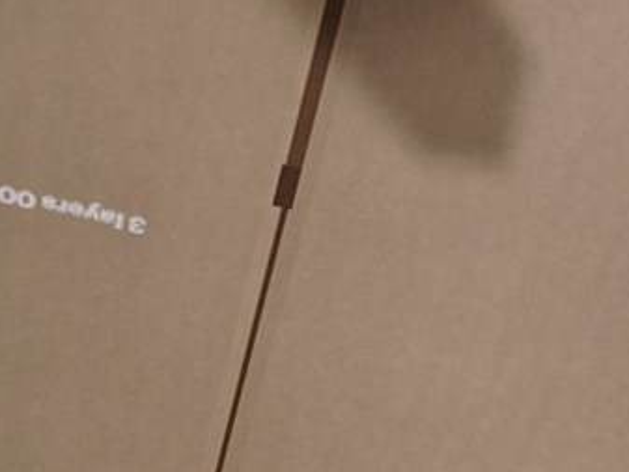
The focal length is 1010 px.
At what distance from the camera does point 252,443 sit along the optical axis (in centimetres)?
17.9

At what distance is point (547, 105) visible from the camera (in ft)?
0.476

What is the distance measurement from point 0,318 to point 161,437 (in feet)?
0.112

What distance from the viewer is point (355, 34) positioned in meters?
0.142

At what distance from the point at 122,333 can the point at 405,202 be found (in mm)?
52

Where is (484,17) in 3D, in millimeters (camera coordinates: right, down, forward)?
(24, -31, 140)

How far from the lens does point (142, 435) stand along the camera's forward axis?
0.588 feet

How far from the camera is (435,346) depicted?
16.6 centimetres

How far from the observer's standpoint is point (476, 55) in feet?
0.467

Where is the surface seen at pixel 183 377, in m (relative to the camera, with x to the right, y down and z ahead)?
(-0.022, 0.024, 0.173)

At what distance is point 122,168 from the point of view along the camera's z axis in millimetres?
155

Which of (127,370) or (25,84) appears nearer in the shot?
(25,84)

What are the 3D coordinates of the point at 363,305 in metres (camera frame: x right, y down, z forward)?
(0.008, 0.011, 0.164)

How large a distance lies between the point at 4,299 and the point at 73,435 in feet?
0.094

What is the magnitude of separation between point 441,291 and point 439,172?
0.021m

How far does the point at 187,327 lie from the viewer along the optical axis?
168 millimetres

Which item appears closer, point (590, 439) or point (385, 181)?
point (385, 181)

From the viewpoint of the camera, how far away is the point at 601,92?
0.470 ft

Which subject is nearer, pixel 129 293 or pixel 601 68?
pixel 601 68

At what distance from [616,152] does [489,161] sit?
0.019 metres
